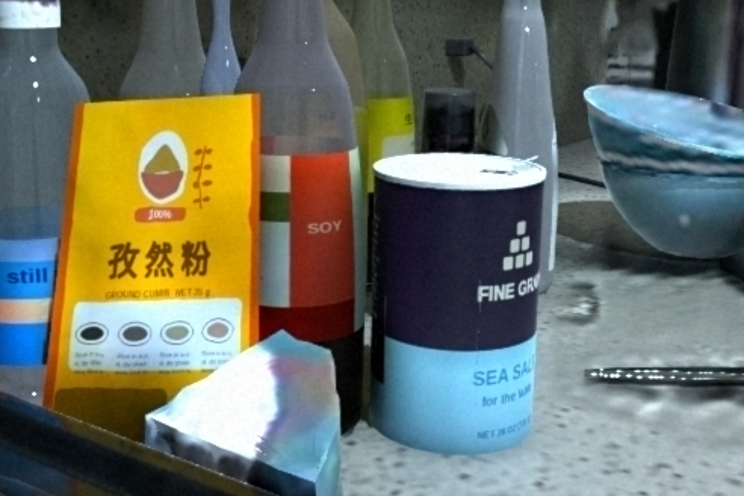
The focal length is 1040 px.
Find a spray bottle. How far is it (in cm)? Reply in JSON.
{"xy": [528, 117], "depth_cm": 74.6}
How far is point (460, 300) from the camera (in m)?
0.50
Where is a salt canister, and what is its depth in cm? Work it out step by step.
Position in the image: (422, 380)
Edges: (455, 454), (459, 152)
Size in pixels = sqrt((459 - 455)**2 + (454 - 152)**2) = 302 px
Physical size ~ 15.5 cm
Depth = focal length * physical size / size in pixels = 1040 * 15.5 / 302 = 53.4 cm
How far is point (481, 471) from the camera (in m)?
0.50
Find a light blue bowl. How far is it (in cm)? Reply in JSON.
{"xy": [685, 133], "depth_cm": 96.8}
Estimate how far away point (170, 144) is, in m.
0.49
